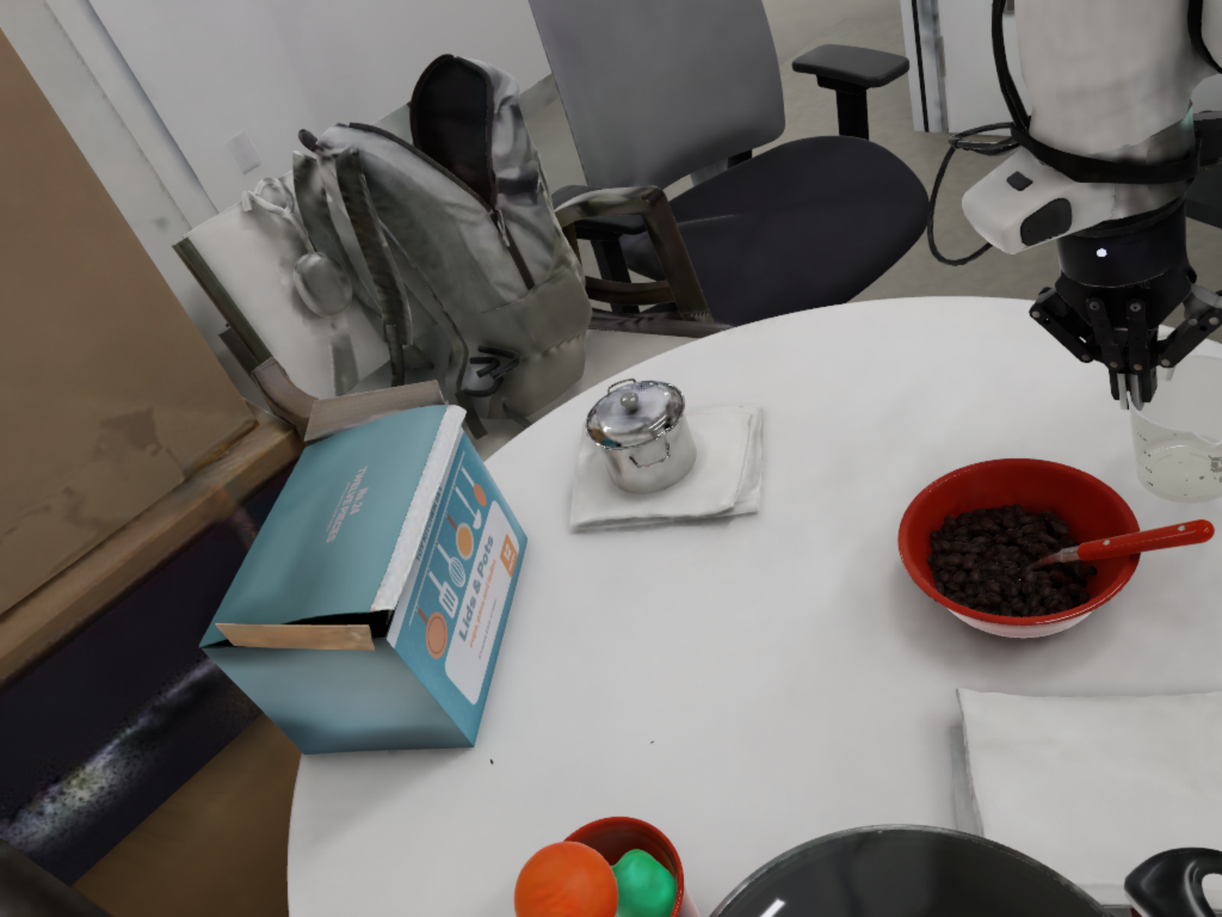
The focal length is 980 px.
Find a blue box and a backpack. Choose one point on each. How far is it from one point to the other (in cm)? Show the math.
Blue box: at (359, 558), depth ≈ 71.3 cm
Backpack: at (470, 195), depth ≈ 125.1 cm
Offset in the image plane ≈ 41.0 cm
Depth offset = 125.1 − 71.3 = 53.8 cm
Straight-line distance = √(offset in the image plane² + depth offset²) = √(41.0² + 53.8²) = 67.6 cm
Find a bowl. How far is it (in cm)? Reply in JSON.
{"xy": [1084, 502], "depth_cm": 73.4}
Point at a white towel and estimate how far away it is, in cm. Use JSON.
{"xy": [724, 493], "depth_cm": 88.6}
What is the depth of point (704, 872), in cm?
65.2
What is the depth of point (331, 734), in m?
0.80
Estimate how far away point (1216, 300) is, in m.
0.63
